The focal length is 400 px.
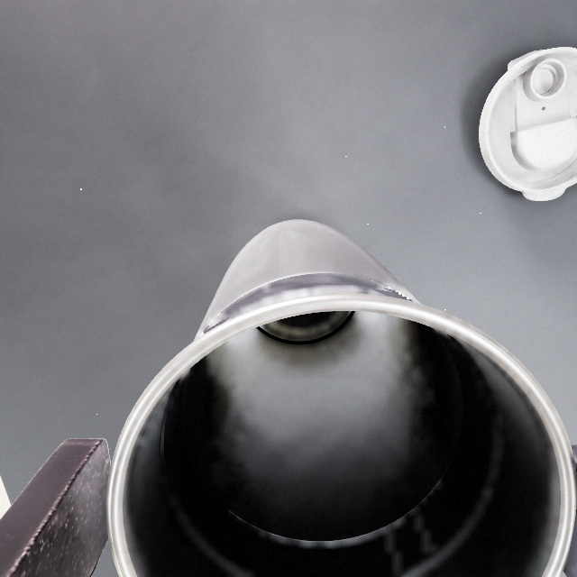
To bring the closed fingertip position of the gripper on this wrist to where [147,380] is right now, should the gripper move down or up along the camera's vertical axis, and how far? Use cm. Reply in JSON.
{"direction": "down", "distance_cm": 3.8}

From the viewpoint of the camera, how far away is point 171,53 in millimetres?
266

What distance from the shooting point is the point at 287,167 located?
281mm

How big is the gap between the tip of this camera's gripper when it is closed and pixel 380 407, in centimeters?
8.9

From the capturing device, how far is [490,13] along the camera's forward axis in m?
0.263

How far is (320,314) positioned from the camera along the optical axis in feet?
0.975

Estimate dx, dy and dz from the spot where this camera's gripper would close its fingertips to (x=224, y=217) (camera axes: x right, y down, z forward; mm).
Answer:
(-53, -84, 195)

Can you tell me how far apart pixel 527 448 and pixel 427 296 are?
230mm

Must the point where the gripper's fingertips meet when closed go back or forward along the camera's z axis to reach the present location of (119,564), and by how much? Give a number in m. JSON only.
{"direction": "back", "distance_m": 0.020}

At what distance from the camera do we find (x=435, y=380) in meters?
0.133

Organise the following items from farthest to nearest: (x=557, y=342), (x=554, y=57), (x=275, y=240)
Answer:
(x=557, y=342) → (x=554, y=57) → (x=275, y=240)

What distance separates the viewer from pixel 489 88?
0.891 feet

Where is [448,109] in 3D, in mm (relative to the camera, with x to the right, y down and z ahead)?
(109, -122, 274)

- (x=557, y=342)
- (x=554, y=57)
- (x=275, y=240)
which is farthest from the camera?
(x=557, y=342)

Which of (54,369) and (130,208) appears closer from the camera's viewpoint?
(130,208)

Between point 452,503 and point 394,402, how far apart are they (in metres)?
0.064

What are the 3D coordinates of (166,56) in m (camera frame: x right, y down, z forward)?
(-0.081, -0.154, 0.267)

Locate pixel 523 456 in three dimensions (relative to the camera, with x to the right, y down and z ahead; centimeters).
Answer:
(4.7, 3.4, 8.0)

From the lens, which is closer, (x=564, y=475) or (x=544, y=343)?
(x=564, y=475)

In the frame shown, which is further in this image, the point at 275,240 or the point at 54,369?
the point at 54,369

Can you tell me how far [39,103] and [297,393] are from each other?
257 millimetres

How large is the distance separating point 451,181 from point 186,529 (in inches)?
10.59

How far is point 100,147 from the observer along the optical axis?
278 mm

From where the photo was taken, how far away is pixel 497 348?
6.4cm

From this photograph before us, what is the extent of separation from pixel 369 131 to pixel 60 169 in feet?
0.707

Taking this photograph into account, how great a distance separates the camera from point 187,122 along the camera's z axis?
275mm

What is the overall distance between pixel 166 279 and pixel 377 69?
206 mm
